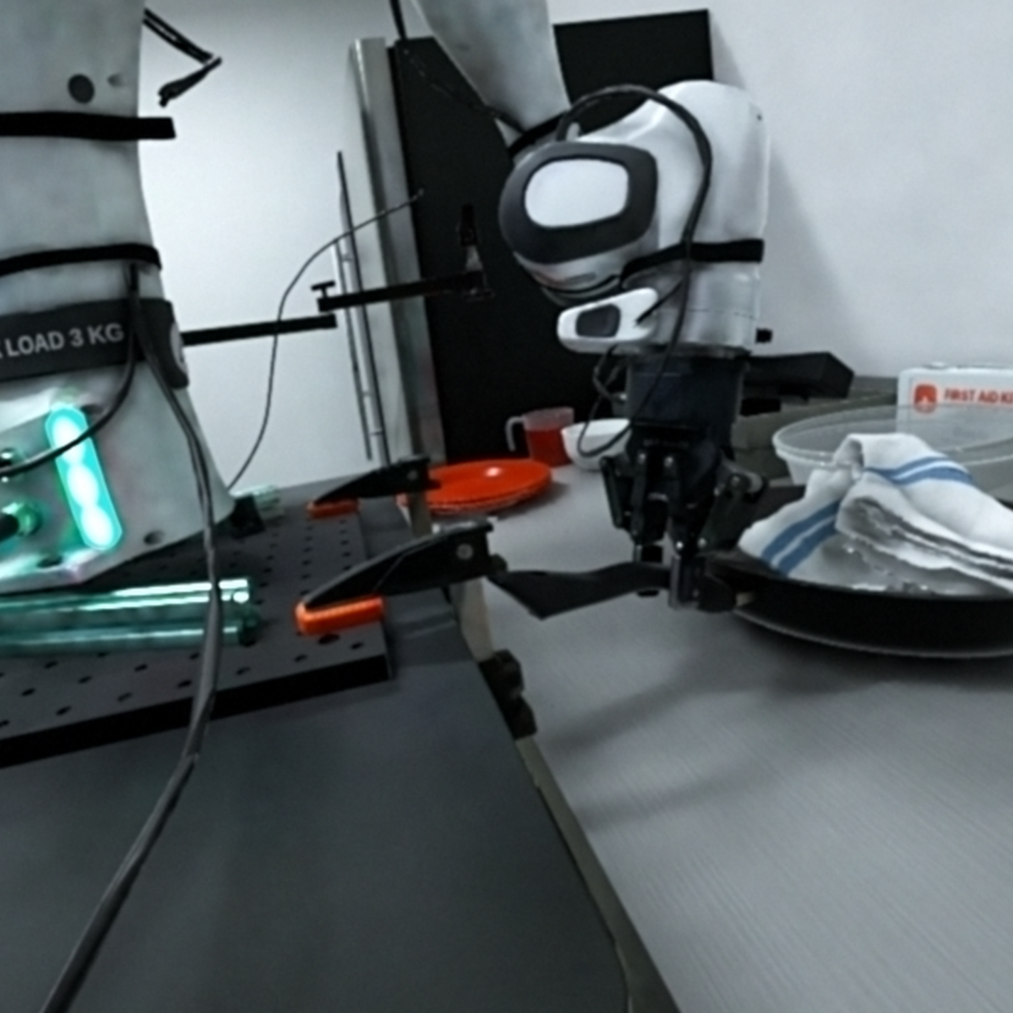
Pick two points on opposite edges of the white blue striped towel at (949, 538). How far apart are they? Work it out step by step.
Physical size ≈ 8.7 cm
Edge pixels: (918, 588), (979, 490)
Size in pixels = √((979 − 918)² + (588 − 490)²) = 115 px
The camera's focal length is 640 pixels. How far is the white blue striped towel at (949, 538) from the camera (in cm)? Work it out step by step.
Depth = focal length × physical size / size in pixels = 640 × 8.7 / 115 = 48.4 cm
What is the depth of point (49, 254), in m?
0.34
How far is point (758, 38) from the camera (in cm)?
119.5
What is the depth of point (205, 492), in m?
0.30
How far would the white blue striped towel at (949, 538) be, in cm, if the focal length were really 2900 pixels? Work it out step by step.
Depth = focal length × physical size / size in pixels = 2900 × 8.7 / 115 = 219.4 cm
